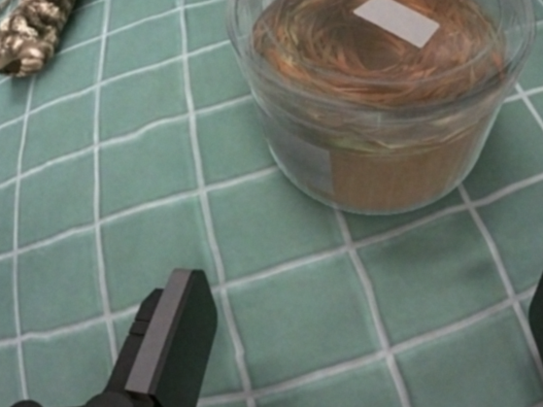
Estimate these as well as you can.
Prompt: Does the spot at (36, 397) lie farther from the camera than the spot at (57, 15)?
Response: No

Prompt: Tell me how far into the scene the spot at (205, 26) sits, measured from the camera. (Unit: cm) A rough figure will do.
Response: 20

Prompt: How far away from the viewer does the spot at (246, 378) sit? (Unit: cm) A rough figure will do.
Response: 13

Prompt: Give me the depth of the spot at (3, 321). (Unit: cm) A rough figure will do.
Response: 16

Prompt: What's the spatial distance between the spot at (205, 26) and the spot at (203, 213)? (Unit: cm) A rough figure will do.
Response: 10

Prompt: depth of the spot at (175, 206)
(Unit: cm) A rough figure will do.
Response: 16

